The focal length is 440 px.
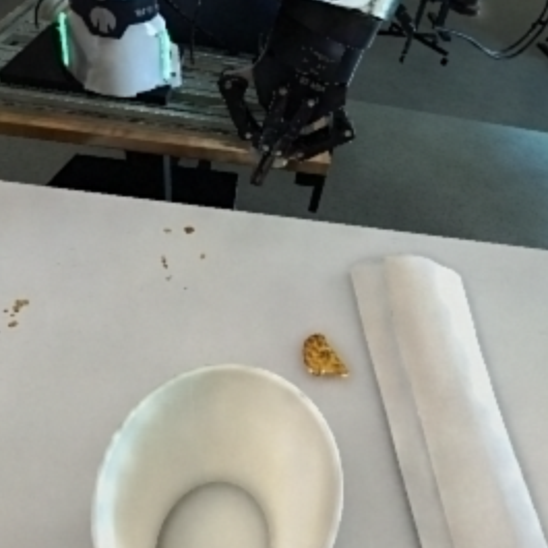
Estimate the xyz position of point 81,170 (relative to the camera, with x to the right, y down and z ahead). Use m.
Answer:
(-0.555, -0.332, 1.345)

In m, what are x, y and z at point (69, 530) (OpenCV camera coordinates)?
(-0.103, 0.128, 0.265)

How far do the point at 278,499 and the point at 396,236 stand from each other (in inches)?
10.94

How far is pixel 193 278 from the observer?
378mm

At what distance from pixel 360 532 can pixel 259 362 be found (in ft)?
0.398

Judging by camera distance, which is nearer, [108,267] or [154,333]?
[154,333]

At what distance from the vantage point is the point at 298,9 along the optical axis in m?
0.287

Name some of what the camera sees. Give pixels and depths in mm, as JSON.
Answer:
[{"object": "white paper cup", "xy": [228, 546], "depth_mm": 258}, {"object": "folded white paper", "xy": [441, 387], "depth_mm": 317}]

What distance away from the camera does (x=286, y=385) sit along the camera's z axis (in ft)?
0.659

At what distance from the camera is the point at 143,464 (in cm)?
21.1

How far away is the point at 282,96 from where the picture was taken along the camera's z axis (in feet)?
1.128

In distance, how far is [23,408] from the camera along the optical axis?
30.2cm

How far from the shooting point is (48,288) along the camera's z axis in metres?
0.357

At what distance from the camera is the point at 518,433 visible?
1.059 feet

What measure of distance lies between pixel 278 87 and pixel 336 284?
0.174m

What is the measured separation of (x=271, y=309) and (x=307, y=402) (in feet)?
0.570
